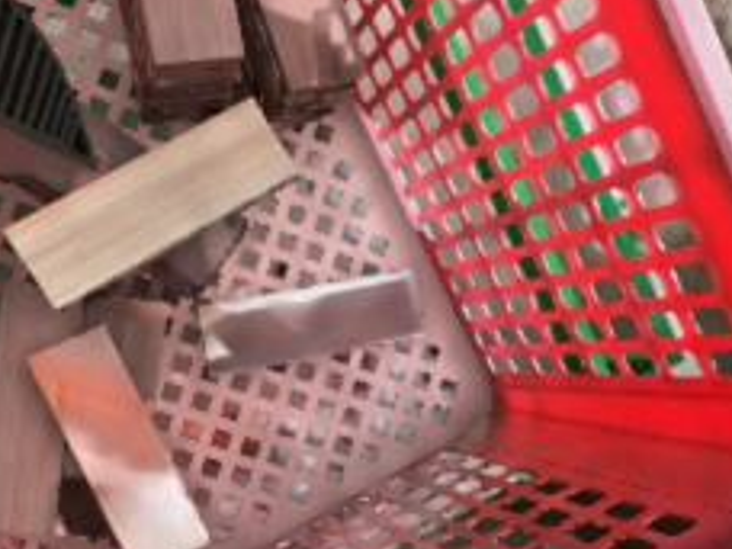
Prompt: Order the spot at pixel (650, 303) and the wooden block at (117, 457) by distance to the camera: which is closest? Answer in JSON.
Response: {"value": "spot at pixel (650, 303)"}

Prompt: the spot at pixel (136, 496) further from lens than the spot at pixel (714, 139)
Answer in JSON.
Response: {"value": true}

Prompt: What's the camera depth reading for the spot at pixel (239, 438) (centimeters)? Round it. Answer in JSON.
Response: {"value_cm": 72}

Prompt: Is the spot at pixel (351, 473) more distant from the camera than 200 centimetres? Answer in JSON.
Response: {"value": false}

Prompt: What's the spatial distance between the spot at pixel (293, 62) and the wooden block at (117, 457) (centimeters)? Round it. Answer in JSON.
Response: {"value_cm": 25}

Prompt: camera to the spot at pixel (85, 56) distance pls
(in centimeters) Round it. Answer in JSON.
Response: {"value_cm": 72}

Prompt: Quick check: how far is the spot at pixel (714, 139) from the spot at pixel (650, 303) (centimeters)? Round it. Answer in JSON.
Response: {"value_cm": 12}

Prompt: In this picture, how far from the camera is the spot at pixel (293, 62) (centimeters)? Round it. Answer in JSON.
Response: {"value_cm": 62}

